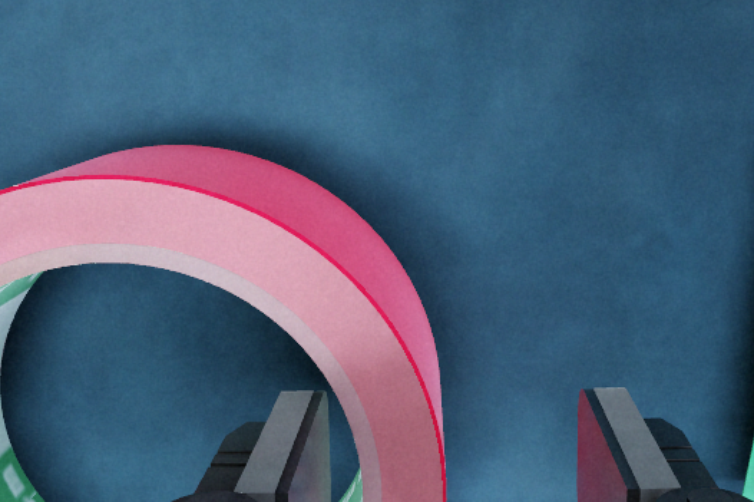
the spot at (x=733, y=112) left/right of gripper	right
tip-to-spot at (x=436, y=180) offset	left 0.3 cm; up 3.6 cm; forward 4.8 cm
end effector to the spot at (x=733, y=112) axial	4.9 cm
